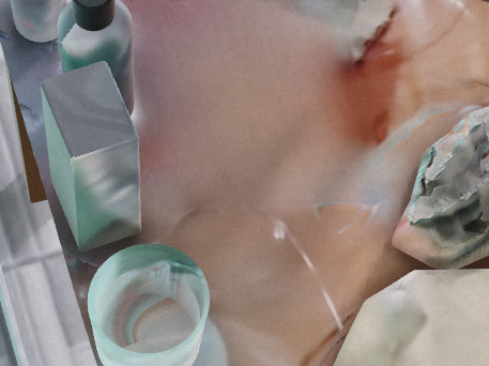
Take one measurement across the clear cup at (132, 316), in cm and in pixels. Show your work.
Real span ≈ 4.9 cm
Edges: (89, 316), (207, 316)
Span in the image = 207 - 89 = 118 px
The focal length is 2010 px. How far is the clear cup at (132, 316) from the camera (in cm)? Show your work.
Distance = focal length · real span / span in the image = 2010 · 4.9 / 118 = 83.5 cm
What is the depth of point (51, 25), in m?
0.928
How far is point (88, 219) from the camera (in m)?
0.874
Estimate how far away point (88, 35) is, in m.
0.845
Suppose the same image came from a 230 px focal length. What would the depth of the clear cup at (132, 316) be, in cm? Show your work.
Distance = focal length · real span / span in the image = 230 · 4.9 / 118 = 9.6 cm
